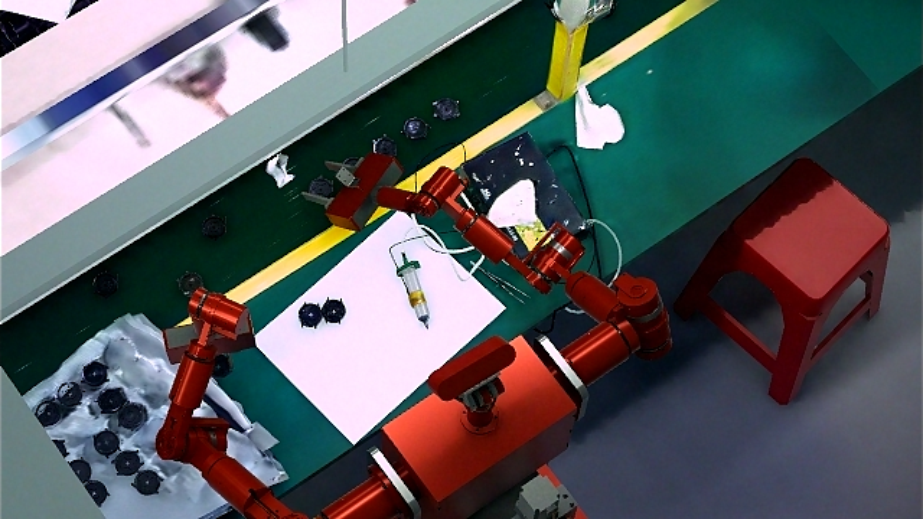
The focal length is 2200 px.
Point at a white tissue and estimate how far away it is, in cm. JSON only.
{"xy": [602, 127], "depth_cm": 459.5}
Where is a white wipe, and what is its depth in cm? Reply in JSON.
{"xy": [522, 212], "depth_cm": 444.9}
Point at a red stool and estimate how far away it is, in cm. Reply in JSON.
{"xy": [793, 235], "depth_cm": 483.1}
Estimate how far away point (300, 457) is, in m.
4.292
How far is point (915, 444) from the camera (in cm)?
513.1
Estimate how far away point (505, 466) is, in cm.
389.0
